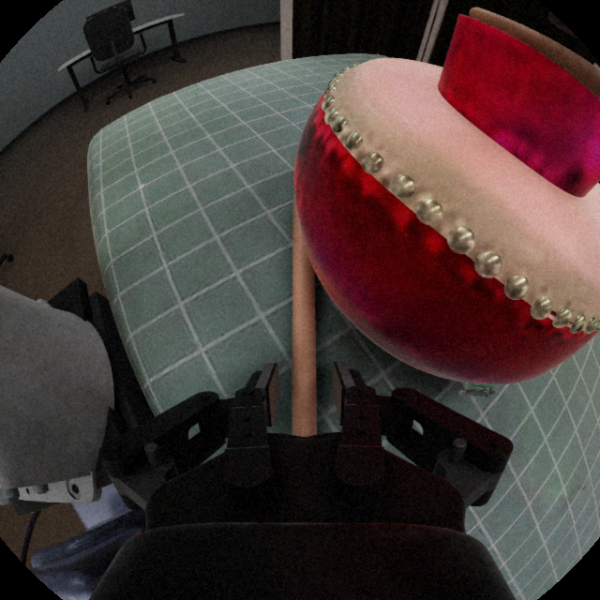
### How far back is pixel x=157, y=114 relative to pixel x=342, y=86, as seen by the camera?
20.2 cm.

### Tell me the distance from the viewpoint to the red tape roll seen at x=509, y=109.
5.9 cm.

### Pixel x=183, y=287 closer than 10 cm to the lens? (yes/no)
No.

